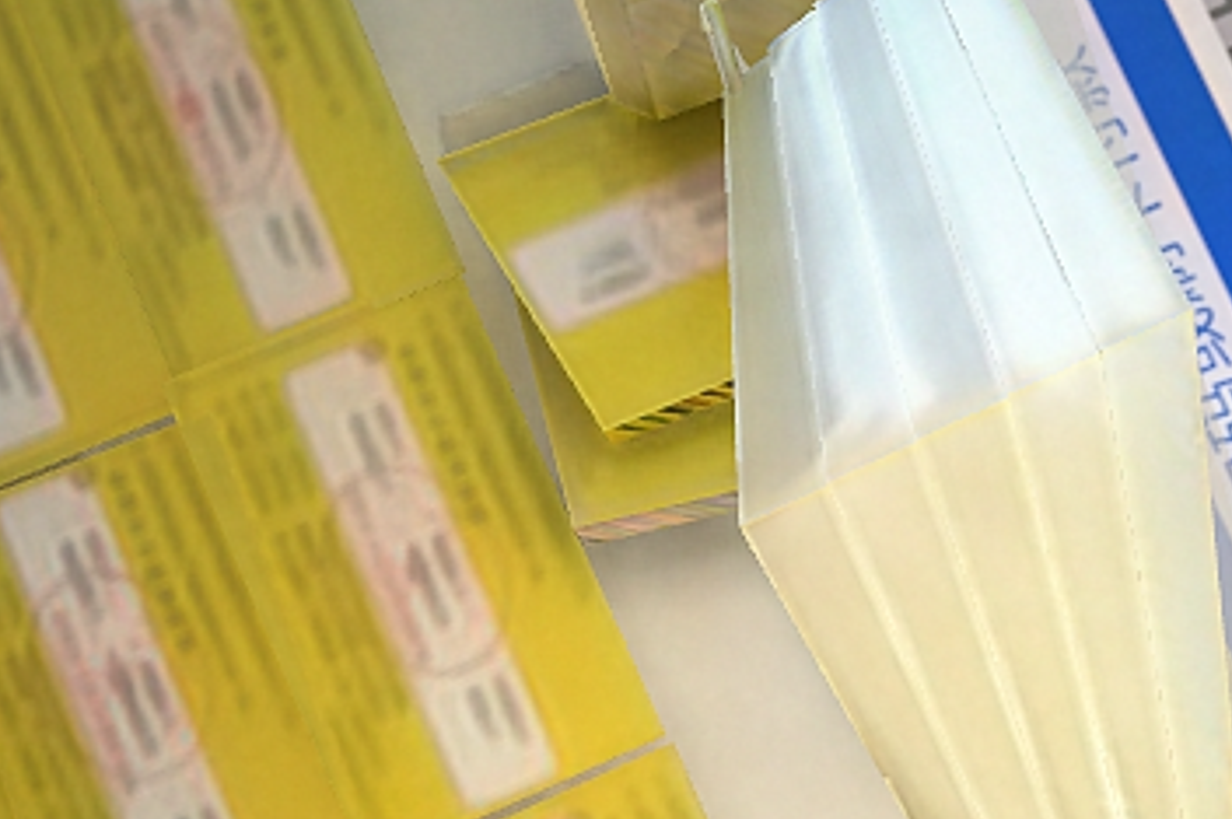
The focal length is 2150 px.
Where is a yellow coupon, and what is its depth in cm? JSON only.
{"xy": [138, 635], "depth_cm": 36.8}
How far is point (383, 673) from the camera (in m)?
0.37
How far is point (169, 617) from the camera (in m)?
0.37
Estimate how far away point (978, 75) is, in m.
0.24
